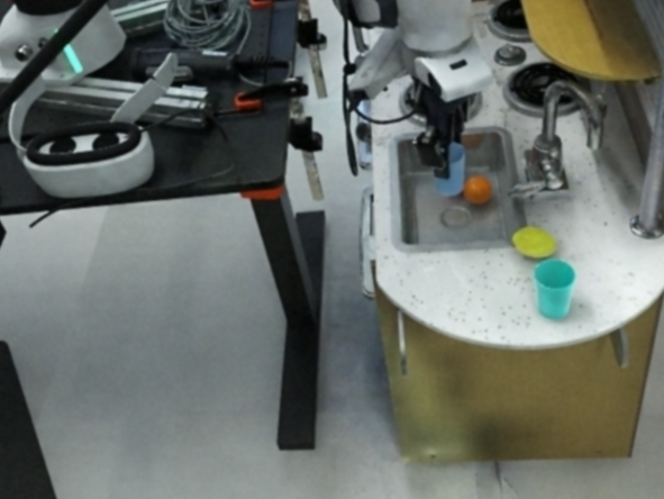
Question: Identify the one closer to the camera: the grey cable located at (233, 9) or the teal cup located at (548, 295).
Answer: the teal cup

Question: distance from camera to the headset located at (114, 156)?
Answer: 1.17 m

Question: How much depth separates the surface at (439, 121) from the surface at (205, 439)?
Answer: 0.60 m

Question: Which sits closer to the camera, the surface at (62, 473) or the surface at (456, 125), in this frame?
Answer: the surface at (456, 125)

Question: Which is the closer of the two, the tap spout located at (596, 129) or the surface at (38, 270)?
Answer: the tap spout located at (596, 129)

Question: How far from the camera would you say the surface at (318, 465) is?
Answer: 1.70 m

